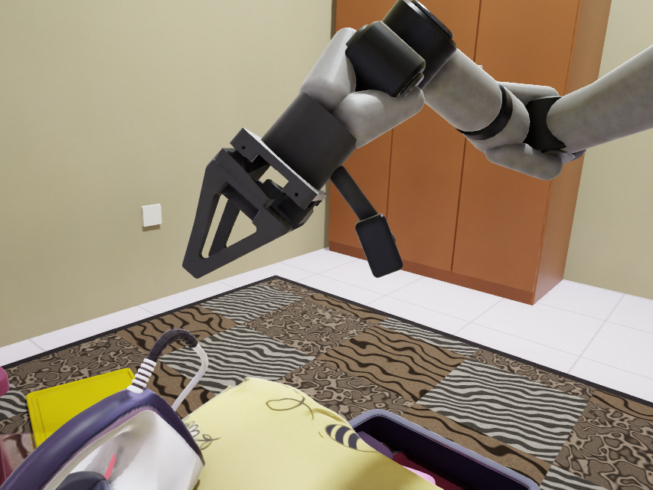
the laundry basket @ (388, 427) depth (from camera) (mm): 1060
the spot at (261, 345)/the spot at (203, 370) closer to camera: spot at (203, 370)
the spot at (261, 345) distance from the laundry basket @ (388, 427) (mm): 850
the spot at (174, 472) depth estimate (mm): 446
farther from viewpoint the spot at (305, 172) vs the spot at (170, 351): spot at (170, 351)
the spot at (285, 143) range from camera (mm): 337
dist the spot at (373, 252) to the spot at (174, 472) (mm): 279
